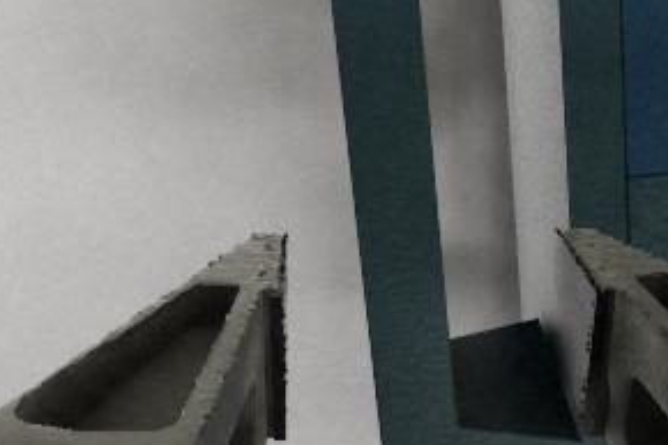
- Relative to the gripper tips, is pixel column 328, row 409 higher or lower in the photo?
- Lower
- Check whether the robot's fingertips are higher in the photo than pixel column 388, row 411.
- Yes
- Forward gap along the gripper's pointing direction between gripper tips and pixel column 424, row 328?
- Around 5.3 centimetres
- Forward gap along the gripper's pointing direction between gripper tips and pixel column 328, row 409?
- Around 12.4 centimetres
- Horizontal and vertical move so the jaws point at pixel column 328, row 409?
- Left: 1.0 centimetres, then down: 12.9 centimetres
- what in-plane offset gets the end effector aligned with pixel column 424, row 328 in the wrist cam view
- Right: 0.7 centimetres, then down: 4.8 centimetres
